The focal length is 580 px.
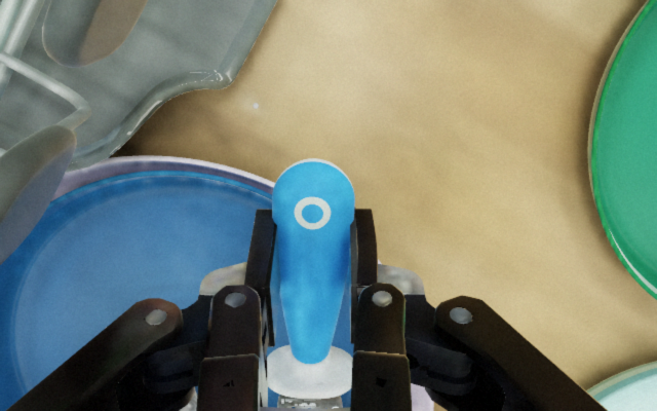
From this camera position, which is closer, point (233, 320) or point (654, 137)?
point (233, 320)

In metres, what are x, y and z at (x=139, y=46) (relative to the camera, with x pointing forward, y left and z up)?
(0.225, 0.074, 0.062)

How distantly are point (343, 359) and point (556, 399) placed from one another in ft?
0.331

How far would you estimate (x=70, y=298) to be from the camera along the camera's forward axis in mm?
267

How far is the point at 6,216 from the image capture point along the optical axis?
0.124 metres

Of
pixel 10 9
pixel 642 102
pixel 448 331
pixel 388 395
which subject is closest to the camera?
pixel 388 395

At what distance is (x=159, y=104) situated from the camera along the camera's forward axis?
225mm

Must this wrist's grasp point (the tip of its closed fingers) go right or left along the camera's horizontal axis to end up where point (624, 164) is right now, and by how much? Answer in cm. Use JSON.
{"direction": "right", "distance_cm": 13.8}

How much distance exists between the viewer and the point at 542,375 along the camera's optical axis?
4.72 inches

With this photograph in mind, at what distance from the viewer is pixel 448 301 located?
0.139m

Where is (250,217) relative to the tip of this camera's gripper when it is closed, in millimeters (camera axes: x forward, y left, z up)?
(74, 30, 4)

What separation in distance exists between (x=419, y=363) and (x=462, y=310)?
17 mm

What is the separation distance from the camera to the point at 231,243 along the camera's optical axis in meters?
0.262

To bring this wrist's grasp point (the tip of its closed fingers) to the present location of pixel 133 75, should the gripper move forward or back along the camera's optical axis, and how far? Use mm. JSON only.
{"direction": "forward", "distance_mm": 44}

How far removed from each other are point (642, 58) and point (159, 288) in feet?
0.774

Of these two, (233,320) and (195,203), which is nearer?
(233,320)

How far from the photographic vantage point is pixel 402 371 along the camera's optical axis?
0.116 m

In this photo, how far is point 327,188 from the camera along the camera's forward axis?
161 mm

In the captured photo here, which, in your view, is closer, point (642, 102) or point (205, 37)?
point (205, 37)

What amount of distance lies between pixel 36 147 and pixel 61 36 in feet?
0.111

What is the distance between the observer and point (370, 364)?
11.7 cm

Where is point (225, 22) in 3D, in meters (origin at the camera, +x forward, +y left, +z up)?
(0.225, 0.040, 0.071)

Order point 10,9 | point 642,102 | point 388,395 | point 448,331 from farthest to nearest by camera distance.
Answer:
1. point 642,102
2. point 10,9
3. point 448,331
4. point 388,395

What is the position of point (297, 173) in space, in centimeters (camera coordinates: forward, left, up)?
(16.2, 0.9, 0.9)

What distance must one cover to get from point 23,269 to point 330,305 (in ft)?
0.523

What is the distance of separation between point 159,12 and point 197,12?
0.014 m

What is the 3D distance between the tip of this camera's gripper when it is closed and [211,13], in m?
0.101
